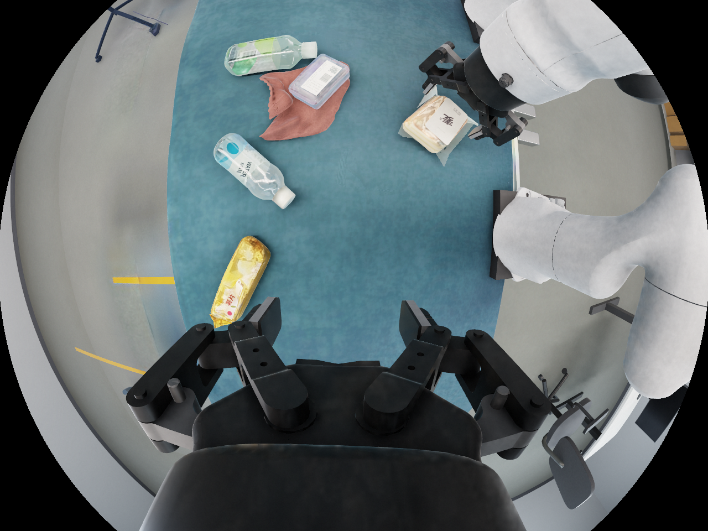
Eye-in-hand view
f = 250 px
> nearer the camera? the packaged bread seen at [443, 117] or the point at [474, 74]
The point at [474, 74].
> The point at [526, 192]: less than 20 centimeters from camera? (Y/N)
N.
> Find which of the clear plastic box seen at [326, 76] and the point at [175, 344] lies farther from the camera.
The clear plastic box seen at [326, 76].
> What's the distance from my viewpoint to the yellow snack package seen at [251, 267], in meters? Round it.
0.38 meters.
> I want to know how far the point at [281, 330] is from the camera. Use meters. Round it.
0.44 meters.
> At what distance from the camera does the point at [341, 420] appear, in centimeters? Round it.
6 centimeters.
